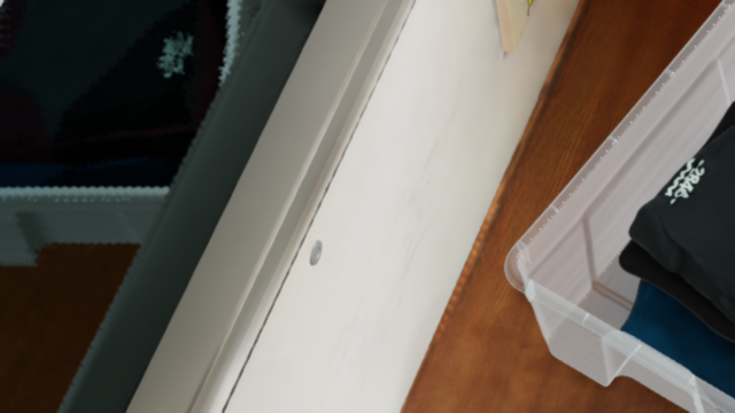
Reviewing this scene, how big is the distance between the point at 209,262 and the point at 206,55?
0.161m

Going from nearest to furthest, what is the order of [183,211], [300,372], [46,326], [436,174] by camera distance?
[46,326] < [183,211] < [300,372] < [436,174]

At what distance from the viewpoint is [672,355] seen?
2.333 m

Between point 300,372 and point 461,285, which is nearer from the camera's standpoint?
point 300,372

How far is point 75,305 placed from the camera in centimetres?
184.8

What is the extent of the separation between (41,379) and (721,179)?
2.391ft

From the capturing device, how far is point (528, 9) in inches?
94.44

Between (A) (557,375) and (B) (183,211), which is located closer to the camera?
(B) (183,211)

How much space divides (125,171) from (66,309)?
0.332 feet

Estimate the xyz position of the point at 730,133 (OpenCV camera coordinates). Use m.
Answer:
(0.300, -0.060, 2.386)

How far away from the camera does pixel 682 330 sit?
2347mm

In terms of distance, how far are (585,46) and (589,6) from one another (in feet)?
0.146

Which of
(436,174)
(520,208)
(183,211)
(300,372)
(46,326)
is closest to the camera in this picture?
(46,326)

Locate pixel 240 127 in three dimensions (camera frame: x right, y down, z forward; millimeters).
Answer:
(-90, -56, 2042)

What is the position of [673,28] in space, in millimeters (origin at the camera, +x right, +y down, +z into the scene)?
(272, -158, 2564)

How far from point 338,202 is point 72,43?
410 mm

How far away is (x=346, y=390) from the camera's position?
224.3 centimetres

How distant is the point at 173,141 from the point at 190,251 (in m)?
0.106

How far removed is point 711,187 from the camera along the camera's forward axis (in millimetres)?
2343

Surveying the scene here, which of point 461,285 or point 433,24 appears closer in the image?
point 433,24

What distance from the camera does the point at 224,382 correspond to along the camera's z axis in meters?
1.988

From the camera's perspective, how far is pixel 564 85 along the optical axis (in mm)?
2547

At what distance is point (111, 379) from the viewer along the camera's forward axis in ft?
6.345
